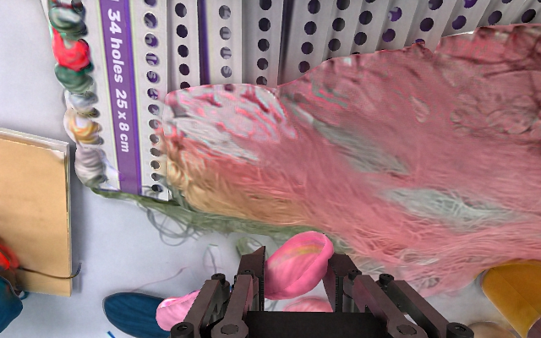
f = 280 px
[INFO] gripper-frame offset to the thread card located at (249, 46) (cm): 3.0 left, 14.7 up and 3.6 forward
